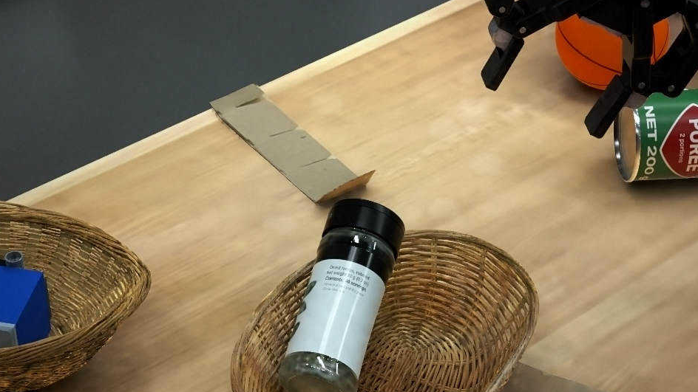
Taking depth into account, the brown basket at (400, 366) and the cardboard strip at (313, 164) are 0.24 m apart.
From the camera's viewpoint, the farther of the brown basket at (400, 366) and the cardboard strip at (313, 164) is the cardboard strip.
From the viewpoint of this photo, the point at (628, 232) is 1.33 m away.
Out of the point at (164, 198) and the point at (583, 5), closest to the camera is the point at (583, 5).
The distance between the lens and the point at (264, 269) is 1.28 m.
